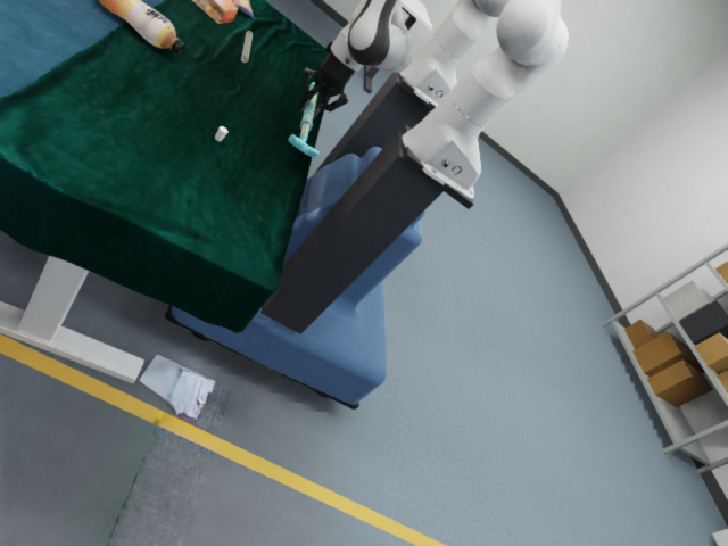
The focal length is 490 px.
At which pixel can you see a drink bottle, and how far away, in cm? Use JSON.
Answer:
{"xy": [145, 17], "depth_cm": 106.7}

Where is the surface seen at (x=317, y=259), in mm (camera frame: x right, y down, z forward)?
(-122, -35, 1298)

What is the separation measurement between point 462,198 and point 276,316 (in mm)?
640

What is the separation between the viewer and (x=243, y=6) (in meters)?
1.57

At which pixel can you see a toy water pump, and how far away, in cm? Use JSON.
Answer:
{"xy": [311, 151], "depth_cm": 114.5}

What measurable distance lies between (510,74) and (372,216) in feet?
1.43

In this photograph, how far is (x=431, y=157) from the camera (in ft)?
3.59

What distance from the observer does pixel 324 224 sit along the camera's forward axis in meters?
1.33

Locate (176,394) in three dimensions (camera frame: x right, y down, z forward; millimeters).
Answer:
(-532, 344, 1398)

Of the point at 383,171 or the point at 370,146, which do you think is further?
the point at 370,146

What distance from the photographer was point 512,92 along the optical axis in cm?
103.9

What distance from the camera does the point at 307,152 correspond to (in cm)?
114.6

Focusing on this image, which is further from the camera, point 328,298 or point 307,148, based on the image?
point 328,298

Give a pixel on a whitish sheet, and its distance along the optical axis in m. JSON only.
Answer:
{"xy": [172, 381], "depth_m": 1.401}

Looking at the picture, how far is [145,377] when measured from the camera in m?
1.39

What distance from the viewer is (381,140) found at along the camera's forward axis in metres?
1.61

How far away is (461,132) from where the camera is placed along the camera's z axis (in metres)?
1.08

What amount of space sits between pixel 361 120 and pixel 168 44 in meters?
0.69

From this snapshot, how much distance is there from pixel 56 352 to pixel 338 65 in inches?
40.23

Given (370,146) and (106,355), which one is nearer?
(106,355)
